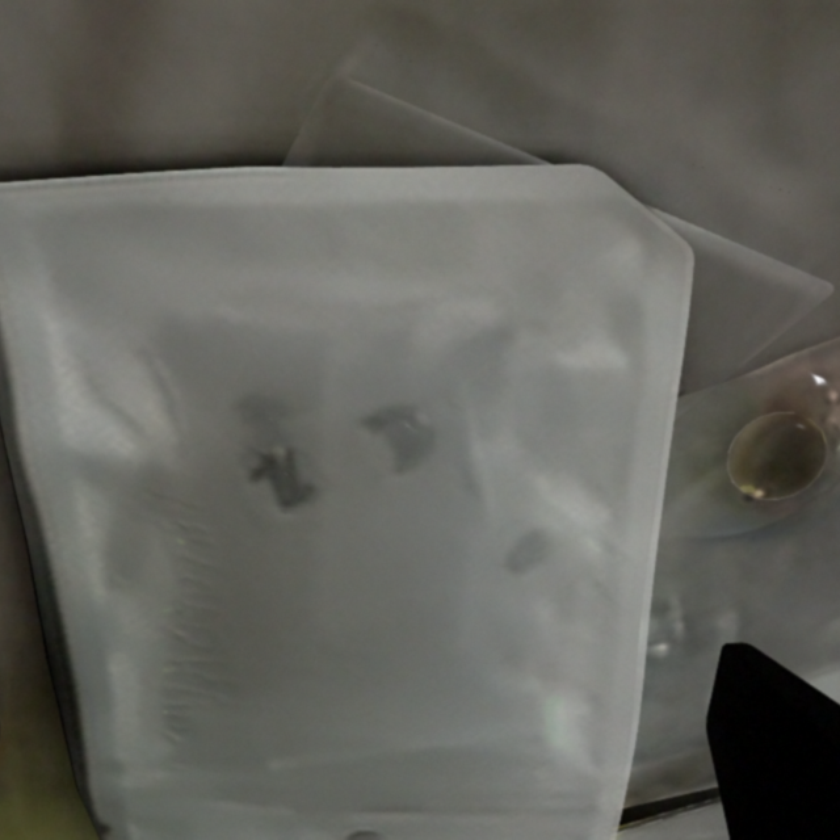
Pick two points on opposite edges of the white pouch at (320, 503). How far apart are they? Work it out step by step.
True size ≈ 7.5 cm
Opposite edges: (18, 506), (662, 501)
Size in the image = √((662 - 18)² + (506 - 501)²) = 644 px
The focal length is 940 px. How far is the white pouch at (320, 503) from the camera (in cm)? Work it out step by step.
Distance = focal length · true size / size in the image = 940 · 7.5 / 644 = 10.9 cm
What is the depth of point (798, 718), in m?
0.090
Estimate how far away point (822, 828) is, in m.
0.086
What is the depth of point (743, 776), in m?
0.104
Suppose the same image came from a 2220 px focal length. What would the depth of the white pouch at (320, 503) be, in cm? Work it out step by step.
Distance = focal length · true size / size in the image = 2220 · 7.5 / 644 = 25.9 cm
